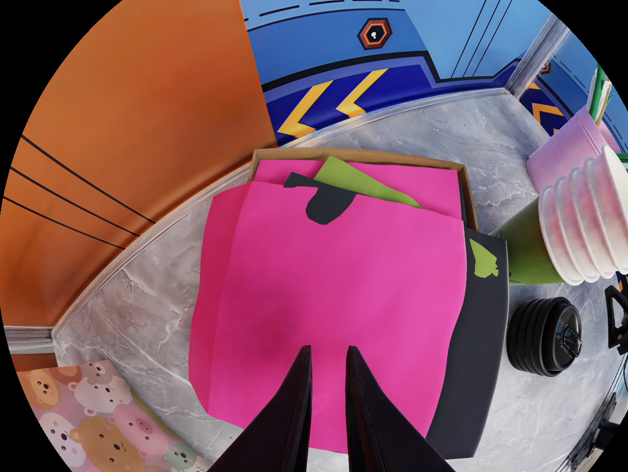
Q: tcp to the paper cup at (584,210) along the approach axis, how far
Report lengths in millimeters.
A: 19mm
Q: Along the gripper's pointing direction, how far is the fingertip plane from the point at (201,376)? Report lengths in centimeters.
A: 1.4cm
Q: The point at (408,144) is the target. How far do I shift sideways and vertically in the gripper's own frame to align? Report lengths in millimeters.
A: 98mm right; 91mm up
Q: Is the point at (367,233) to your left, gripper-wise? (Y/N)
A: N
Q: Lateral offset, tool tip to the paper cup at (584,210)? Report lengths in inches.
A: 6.4in right
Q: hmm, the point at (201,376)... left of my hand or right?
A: left
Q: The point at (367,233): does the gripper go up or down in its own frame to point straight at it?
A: up
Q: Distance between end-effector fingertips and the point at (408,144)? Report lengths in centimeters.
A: 26.5cm
